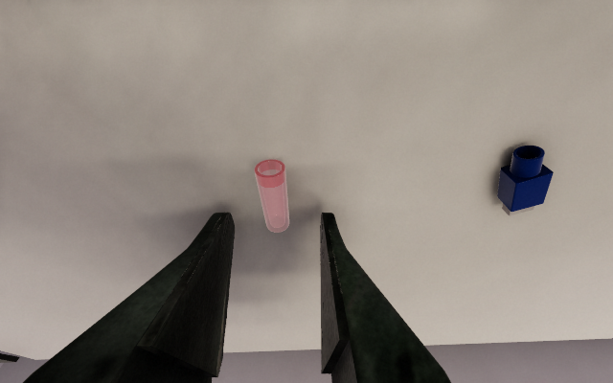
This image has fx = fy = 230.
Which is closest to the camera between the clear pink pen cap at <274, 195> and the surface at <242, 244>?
the clear pink pen cap at <274, 195>
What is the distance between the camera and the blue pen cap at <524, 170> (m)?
0.099 m
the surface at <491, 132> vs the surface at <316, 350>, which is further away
the surface at <316, 350>
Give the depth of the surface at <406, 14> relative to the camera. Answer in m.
0.070 m
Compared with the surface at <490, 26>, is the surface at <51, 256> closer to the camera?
no
